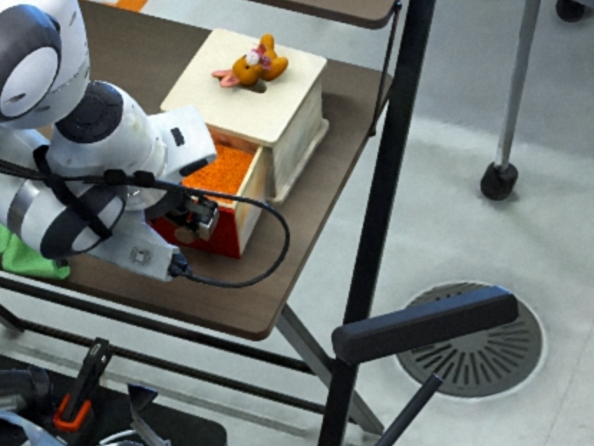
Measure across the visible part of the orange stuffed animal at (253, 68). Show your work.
Actual size ≈ 7.1 cm
Edge pixels: (227, 87), (275, 53)
Size in the image = √((275 - 227)² + (87 - 53)²) = 59 px
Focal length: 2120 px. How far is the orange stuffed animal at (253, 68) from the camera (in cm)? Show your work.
Depth = focal length × actual size / size in the image = 2120 × 7.1 / 59 = 255.1 cm
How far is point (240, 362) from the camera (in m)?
3.245
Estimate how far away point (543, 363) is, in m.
3.242
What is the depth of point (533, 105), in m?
3.611
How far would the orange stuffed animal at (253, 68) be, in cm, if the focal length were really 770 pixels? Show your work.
Depth = focal length × actual size / size in the image = 770 × 7.1 / 59 = 92.7 cm
